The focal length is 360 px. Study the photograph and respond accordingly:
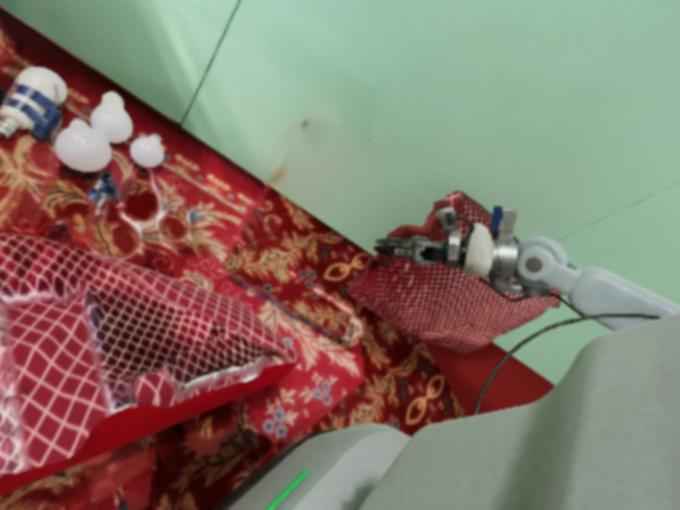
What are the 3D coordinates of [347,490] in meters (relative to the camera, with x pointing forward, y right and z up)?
(0.458, 0.012, -0.301)

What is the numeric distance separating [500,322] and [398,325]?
0.933 ft

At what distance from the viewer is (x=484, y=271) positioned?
1.978 feet

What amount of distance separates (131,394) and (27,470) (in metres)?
0.103

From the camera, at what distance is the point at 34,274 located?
1.658 ft

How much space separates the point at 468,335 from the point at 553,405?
833 mm

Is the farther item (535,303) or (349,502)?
(535,303)

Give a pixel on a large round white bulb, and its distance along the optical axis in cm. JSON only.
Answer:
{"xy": [97, 150], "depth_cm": 67.4}

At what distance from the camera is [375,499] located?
0.857ft

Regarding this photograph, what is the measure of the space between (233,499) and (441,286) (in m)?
0.605

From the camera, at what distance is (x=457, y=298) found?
90.2 cm

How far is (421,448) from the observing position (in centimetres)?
29.2

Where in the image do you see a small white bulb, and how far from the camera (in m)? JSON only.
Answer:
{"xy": [148, 156], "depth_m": 0.756}

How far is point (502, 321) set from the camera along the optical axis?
3.173 ft

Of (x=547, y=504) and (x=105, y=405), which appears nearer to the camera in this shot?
(x=547, y=504)

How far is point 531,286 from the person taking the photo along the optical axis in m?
0.602

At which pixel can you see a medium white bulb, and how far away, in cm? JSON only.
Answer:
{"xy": [113, 126], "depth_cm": 72.8}

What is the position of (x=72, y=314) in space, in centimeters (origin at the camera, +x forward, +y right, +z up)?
(49.6, -34.7, -7.9)

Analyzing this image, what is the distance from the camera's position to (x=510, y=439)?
0.233 meters

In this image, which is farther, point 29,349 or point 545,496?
point 29,349
